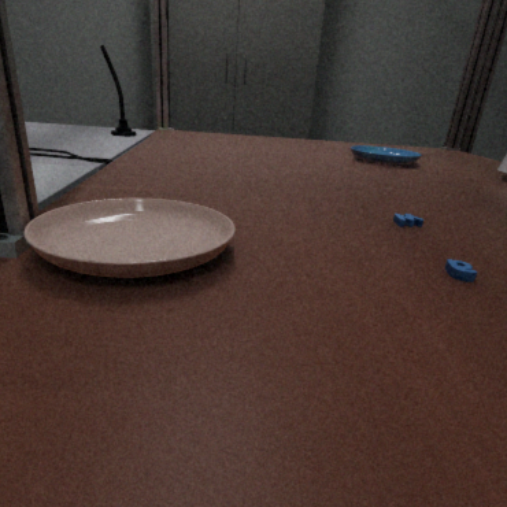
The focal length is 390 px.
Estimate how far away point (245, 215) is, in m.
0.545
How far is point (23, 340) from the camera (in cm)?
25.4
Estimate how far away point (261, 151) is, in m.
1.150
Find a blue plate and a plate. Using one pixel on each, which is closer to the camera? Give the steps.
Blue plate: pixel (387, 156), depth ≈ 104.9 cm
Plate: pixel (176, 226), depth ≈ 46.0 cm
Depths: 46.0 < 104.9
Closer: plate
